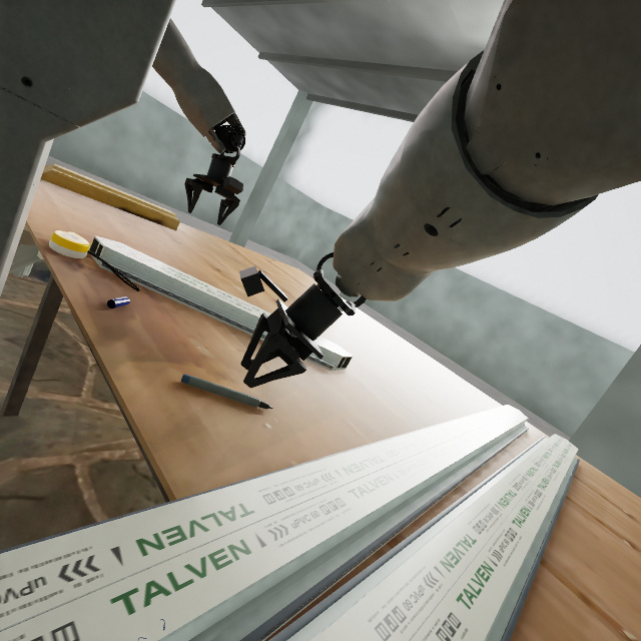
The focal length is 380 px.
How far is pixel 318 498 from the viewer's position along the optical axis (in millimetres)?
363

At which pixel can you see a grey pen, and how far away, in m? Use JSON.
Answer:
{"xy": [208, 385], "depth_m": 0.507}

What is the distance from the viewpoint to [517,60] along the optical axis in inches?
5.48

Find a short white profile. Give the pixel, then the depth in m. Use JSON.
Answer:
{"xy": [158, 278], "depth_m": 0.774}

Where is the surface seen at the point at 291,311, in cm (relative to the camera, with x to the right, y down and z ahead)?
(-3.7, -1.1, 49.0)

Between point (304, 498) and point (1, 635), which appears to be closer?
point (1, 635)

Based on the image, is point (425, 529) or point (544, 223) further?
point (425, 529)

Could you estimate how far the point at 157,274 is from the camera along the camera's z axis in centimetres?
77.1

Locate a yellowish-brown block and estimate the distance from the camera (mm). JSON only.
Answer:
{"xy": [110, 198], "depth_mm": 1294}

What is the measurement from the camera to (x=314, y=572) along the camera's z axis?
31.7 centimetres

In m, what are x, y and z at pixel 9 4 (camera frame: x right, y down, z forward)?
(-0.263, -0.267, 0.319)

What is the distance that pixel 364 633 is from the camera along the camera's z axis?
257 mm

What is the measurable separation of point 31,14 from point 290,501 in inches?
19.01

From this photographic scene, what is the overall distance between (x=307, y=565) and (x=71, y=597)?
180mm

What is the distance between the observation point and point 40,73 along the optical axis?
0.35m

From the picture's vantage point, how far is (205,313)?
0.78 metres

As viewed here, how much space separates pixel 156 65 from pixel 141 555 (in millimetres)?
1039

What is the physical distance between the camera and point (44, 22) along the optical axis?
0.33 meters

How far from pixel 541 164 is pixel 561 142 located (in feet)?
0.04

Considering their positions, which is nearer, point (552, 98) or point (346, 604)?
point (552, 98)
